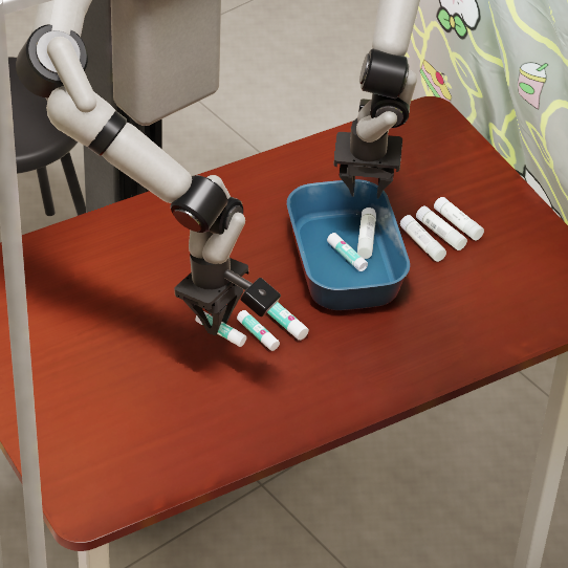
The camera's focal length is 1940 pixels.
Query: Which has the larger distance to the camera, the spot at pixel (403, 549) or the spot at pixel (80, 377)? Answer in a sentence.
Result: The spot at pixel (403, 549) sits farther back.
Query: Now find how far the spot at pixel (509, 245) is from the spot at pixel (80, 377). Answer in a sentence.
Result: I'd say 73 cm.
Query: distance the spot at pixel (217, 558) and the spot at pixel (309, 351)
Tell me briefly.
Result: Around 77 cm.
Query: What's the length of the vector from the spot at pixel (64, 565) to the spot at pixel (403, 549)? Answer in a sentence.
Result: I get 63 cm.
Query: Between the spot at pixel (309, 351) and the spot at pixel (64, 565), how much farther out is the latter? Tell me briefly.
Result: 61 cm, approximately.
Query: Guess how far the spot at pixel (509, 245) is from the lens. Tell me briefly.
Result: 312 cm or so.
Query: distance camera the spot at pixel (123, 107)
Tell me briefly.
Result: Close to 317 cm.
